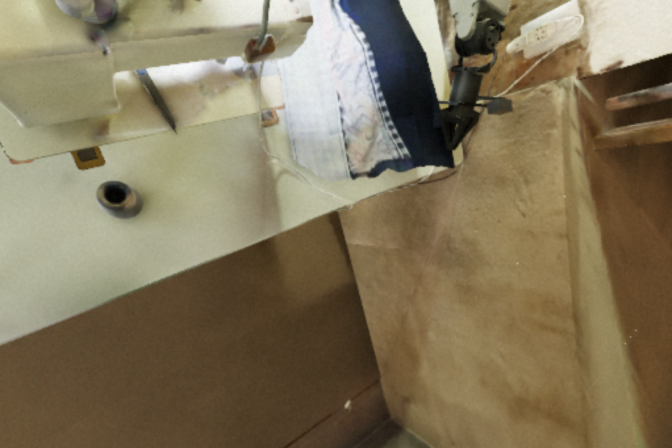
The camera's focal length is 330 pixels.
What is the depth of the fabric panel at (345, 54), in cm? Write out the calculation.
Actual size ≈ 31.1 cm
Edge pixels: (279, 64), (420, 44)
Size in pixels = √((420 − 279)² + (64 − 44)²) = 142 px
Distance = focal length × actual size / size in pixels = 330 × 31.1 / 142 = 72.3 cm
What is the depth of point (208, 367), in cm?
143.4
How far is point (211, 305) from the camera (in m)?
1.424
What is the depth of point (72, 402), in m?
1.204
